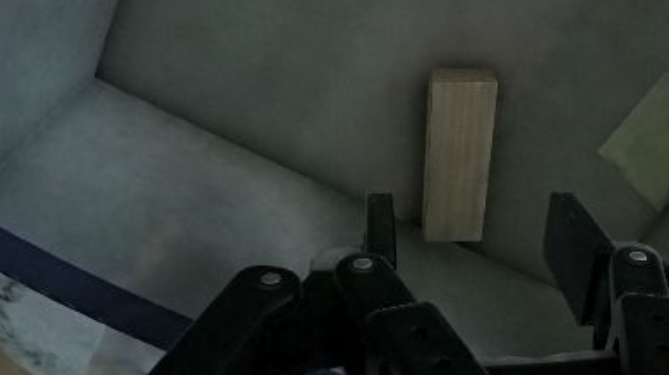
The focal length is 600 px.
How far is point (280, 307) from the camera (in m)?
0.108
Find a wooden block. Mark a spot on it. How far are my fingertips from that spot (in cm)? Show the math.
Where the fingertips would meet: at (468, 219), depth ≈ 17.0 cm
Wooden block: at (464, 172), depth ≈ 23.9 cm
Ahead = object depth - fingertip depth = 23.9 - 17.0 = 6.9 cm
Right of the fingertips ≈ 0.6 cm
Down from the fingertips ≈ -1.4 cm
Distance = √(ahead² + right² + down²) = √(6.9² + 0.6² + (-1.4)²) = 7.1 cm
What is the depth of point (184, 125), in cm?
23.7
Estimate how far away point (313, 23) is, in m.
0.222
